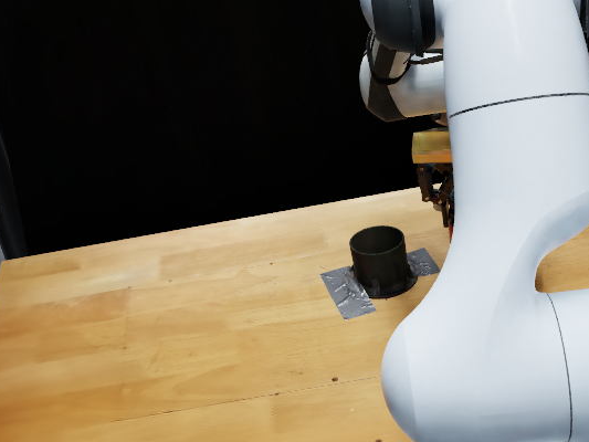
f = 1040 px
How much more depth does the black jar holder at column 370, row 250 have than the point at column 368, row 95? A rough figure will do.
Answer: 31 centimeters.
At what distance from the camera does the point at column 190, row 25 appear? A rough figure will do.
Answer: 182 centimeters.
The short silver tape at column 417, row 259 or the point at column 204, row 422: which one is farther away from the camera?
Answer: The short silver tape at column 417, row 259.
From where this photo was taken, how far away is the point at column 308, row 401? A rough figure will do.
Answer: 134 centimeters.
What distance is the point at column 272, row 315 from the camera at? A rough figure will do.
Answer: 151 centimeters.
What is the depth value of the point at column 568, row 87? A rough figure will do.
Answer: 73 centimeters.
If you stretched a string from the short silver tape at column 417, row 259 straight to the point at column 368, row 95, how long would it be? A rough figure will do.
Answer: 39 centimeters.
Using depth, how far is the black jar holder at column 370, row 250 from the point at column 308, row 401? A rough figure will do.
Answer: 30 centimeters.
